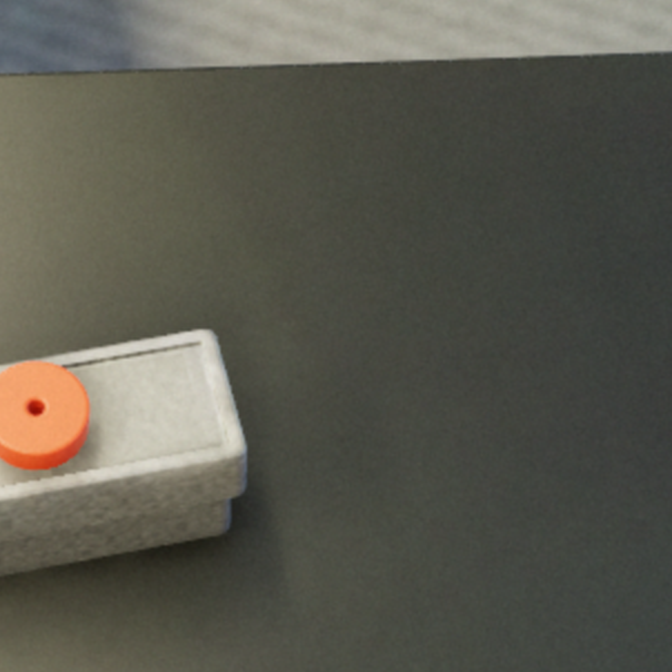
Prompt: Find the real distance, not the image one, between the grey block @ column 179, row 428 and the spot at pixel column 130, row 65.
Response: 1053 mm.

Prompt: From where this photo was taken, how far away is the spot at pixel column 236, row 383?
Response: 904 mm.

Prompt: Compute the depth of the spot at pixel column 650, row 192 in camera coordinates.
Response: 961 mm.

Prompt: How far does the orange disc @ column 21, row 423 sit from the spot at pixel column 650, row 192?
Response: 276 mm.

